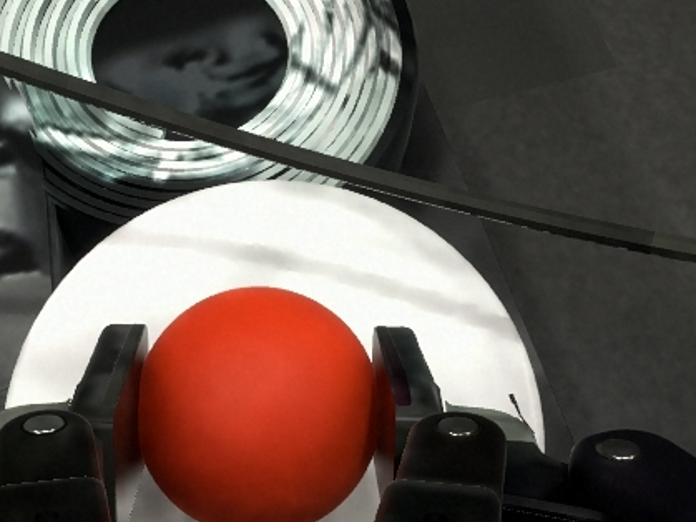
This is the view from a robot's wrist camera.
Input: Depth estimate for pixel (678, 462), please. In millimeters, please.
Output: Approx. 130 mm
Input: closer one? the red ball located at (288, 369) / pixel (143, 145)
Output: The red ball located at (288, 369)
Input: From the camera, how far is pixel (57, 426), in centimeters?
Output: Approx. 13.3 cm
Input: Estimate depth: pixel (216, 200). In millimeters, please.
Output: Approx. 226 mm
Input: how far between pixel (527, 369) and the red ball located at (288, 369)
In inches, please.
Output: Approx. 2.8 in
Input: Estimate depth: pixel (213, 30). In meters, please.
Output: Approx. 0.282 m
